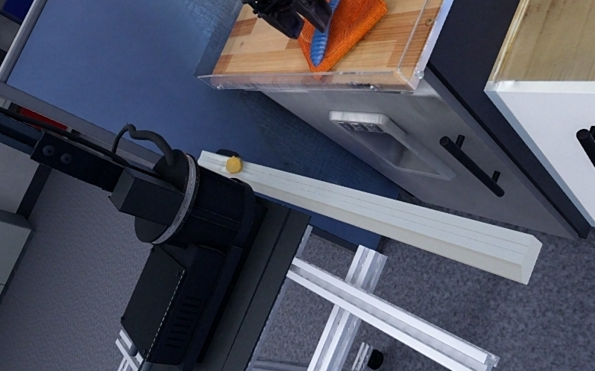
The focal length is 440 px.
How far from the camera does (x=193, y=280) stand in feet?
1.364

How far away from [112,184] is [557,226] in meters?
0.691

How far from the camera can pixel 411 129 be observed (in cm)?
56.4

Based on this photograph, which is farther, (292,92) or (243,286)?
(292,92)

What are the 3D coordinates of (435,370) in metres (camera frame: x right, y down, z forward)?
(0.283, 0.380, 0.870)

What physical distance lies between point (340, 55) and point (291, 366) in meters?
0.565

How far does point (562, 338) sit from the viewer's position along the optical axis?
2.423 feet

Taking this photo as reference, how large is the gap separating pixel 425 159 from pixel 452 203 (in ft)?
0.992

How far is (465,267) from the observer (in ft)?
2.982

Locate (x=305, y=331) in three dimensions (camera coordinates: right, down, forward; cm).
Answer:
(2.1, 39.2, 115.0)

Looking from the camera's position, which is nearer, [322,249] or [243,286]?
[243,286]

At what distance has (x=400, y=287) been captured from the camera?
1.001m

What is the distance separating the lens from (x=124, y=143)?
0.667 metres

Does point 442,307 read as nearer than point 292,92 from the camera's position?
No

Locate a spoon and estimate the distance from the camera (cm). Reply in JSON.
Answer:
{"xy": [316, 55], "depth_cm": 47.6}

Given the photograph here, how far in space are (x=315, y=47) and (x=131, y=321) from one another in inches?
13.78

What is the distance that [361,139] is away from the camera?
678mm

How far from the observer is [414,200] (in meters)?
1.064
